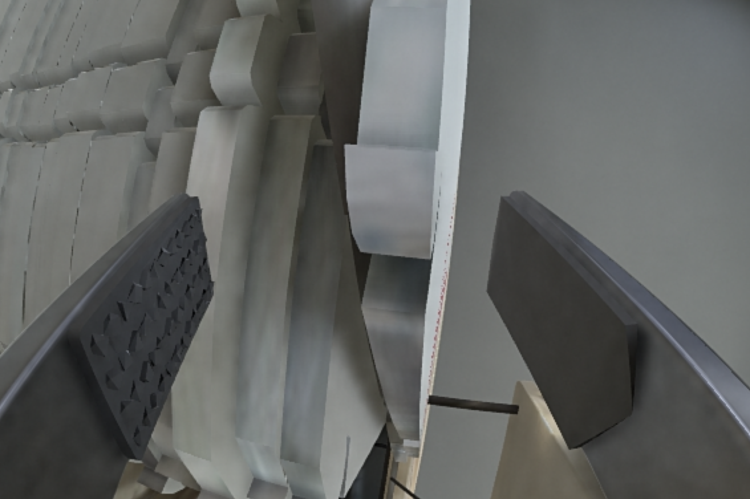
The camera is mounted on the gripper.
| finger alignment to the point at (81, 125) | Left: 13.8 cm, up: 2.0 cm. |
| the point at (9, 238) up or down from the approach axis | Down. |
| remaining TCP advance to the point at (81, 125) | 11.0 cm. |
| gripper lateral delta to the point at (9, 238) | Left: 19.2 cm. |
